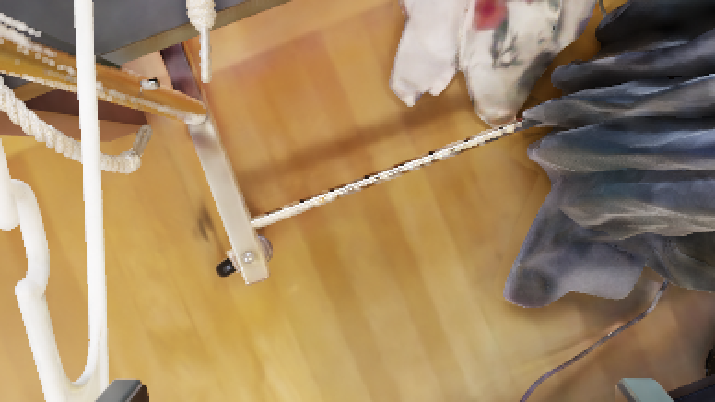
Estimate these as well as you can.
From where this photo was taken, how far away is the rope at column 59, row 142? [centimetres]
The rope at column 59, row 142 appears at a camera distance of 54.1 centimeters.
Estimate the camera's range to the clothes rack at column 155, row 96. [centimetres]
The distance between the lens and the clothes rack at column 155, row 96 is 63.1 centimeters.
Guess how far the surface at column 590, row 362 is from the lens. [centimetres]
The distance from the camera to the surface at column 590, row 362 comes out to 100.1 centimeters.
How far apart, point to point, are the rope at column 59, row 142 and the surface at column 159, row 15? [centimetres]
A string stretched from the rope at column 59, row 142 to the surface at column 159, row 15 would measure 10.4 centimeters.
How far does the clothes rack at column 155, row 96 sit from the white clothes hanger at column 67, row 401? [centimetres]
Straight-line distance, the white clothes hanger at column 67, row 401 to the clothes rack at column 155, row 96: 36.8 centimeters.
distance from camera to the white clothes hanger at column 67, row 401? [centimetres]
The camera is separated from the white clothes hanger at column 67, row 401 by 29.7 centimeters.
